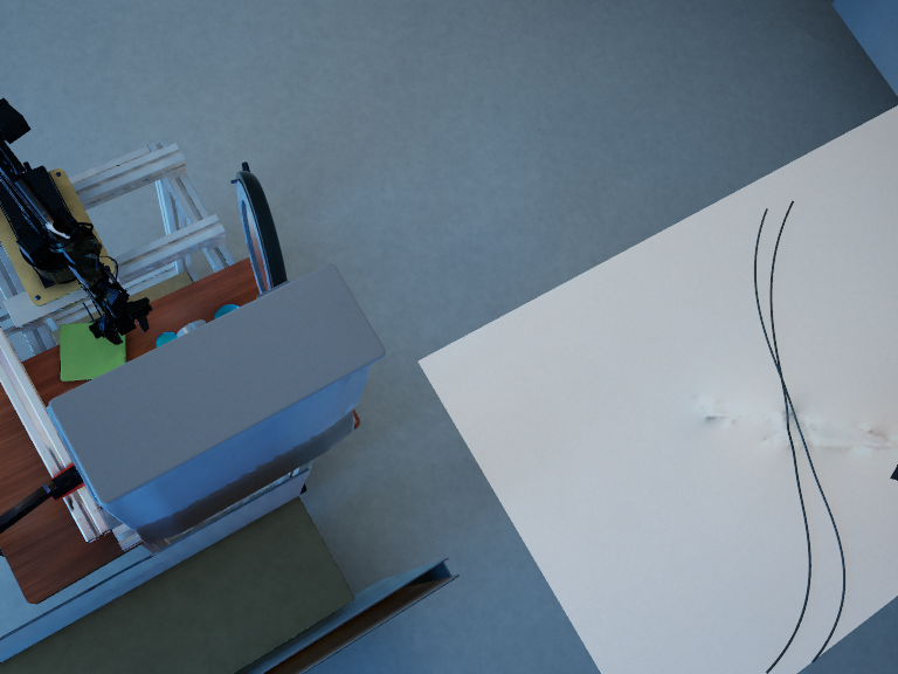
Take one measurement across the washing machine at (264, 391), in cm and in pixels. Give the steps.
Real span ≈ 38.6 cm
Edges: (84, 482), (377, 335)
Span in the image = sqrt((377 - 84)^2 + (482 - 335)^2) = 328 px
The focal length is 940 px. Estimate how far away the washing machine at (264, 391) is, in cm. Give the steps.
Depth = focal length * real span / span in the image = 940 * 38.6 / 328 = 110.6 cm
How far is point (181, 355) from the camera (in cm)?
113.8
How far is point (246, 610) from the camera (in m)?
1.667
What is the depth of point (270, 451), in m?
1.360
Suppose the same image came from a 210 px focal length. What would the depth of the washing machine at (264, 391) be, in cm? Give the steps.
Depth = focal length * real span / span in the image = 210 * 38.6 / 328 = 24.7 cm
